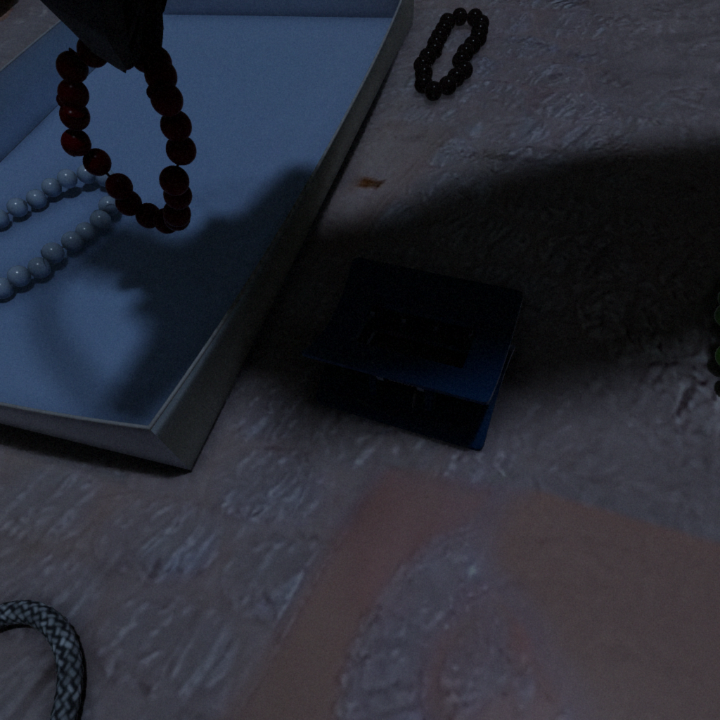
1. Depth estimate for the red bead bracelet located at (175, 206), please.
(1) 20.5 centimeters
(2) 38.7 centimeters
(1) 20.5 centimeters
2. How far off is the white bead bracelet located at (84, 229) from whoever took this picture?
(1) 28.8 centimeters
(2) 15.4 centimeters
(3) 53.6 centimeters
(1) 28.8 centimeters
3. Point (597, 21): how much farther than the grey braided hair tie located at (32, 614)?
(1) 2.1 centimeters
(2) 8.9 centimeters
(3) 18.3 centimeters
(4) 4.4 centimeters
(3) 18.3 centimeters
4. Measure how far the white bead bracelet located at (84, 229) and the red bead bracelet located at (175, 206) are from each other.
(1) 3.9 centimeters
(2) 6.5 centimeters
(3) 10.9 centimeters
(3) 10.9 centimeters
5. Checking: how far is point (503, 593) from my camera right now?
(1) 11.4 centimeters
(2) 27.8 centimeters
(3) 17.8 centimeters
(3) 17.8 centimeters
